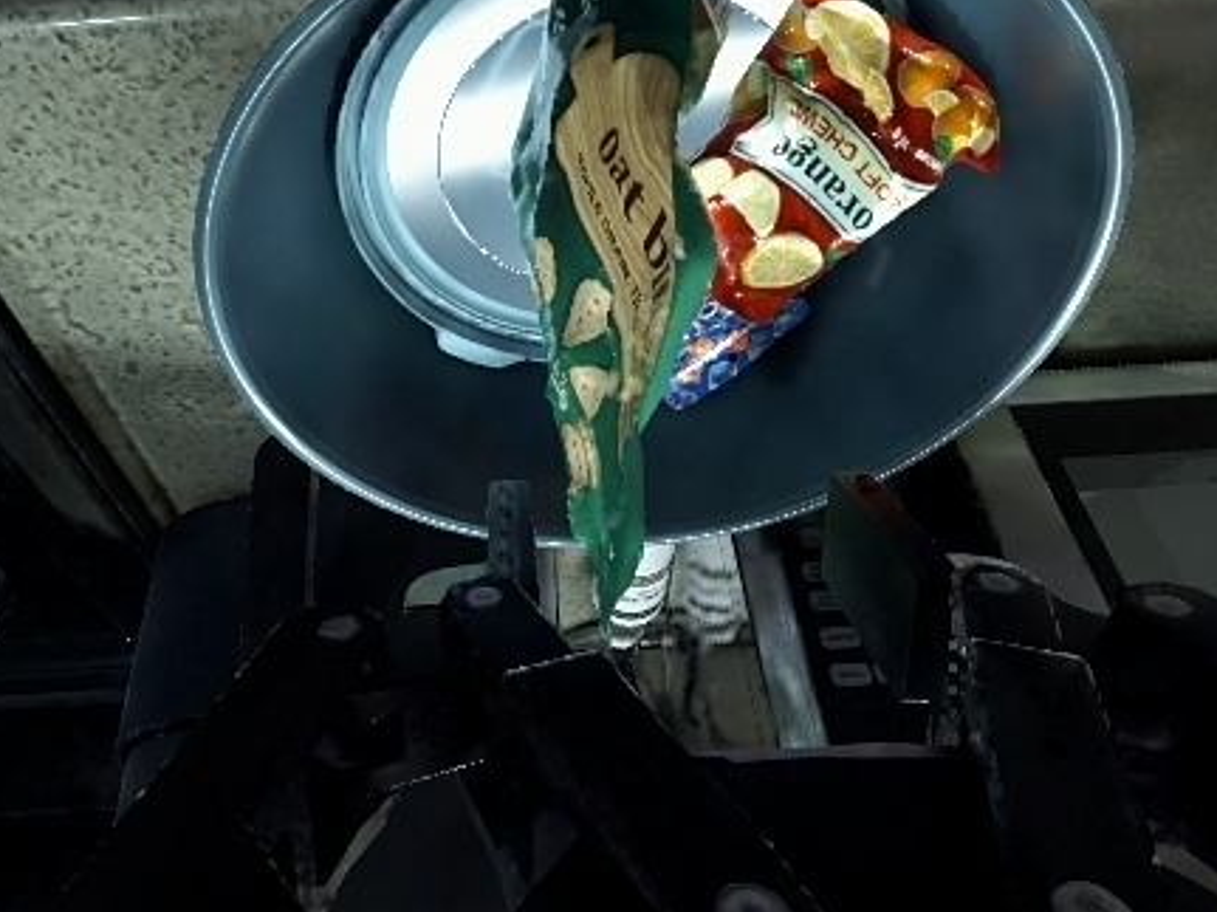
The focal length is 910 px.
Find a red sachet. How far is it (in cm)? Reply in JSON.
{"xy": [825, 94], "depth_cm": 32.4}
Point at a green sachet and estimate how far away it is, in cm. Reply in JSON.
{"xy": [602, 241], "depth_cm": 22.9}
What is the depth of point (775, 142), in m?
0.329
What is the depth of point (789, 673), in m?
0.390
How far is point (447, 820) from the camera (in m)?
0.451
